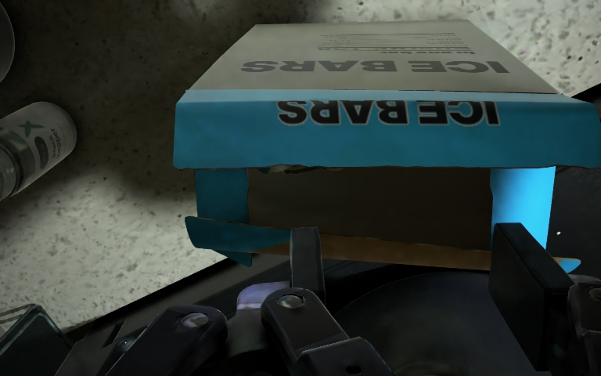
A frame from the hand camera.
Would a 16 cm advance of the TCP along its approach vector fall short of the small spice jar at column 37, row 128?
Yes

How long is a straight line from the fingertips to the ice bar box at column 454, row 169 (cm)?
About 18.2 cm

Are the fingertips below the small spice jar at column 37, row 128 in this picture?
Yes

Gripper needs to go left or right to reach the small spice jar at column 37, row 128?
Left

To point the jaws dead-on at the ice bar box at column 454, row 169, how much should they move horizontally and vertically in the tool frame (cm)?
Right: 6.0 cm / down: 3.2 cm

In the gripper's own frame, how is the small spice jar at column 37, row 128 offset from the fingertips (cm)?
Left: 19.7 cm / down: 2.9 cm / forward: 25.2 cm

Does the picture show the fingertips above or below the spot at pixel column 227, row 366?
Above

